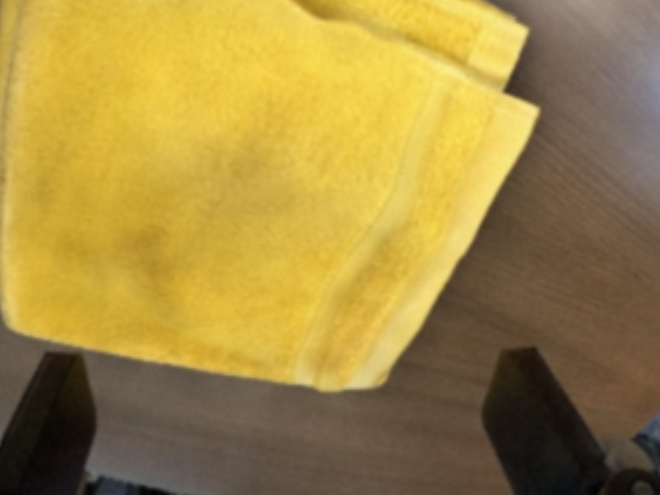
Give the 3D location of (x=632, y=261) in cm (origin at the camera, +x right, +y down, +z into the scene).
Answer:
(16.3, 0.7, 24.6)

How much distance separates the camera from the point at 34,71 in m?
0.116

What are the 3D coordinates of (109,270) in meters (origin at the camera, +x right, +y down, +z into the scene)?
(-0.082, 0.009, 0.180)

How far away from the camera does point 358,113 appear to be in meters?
0.160

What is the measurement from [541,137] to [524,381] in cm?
13.5

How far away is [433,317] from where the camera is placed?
9.53 inches

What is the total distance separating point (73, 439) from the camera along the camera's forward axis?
84 millimetres

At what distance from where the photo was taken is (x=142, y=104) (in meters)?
0.138

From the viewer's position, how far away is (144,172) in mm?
160

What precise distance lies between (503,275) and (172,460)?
0.213 meters

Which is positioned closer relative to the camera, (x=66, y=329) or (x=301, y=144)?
(x=301, y=144)

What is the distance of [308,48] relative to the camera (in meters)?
0.145

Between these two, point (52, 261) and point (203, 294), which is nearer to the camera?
point (52, 261)

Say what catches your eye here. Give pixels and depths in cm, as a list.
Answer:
- yellow towel (240, 188): 16.9 cm

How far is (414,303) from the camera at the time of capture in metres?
0.199

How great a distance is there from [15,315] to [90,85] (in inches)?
3.78

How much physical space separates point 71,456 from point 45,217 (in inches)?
3.66

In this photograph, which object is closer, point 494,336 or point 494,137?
point 494,137
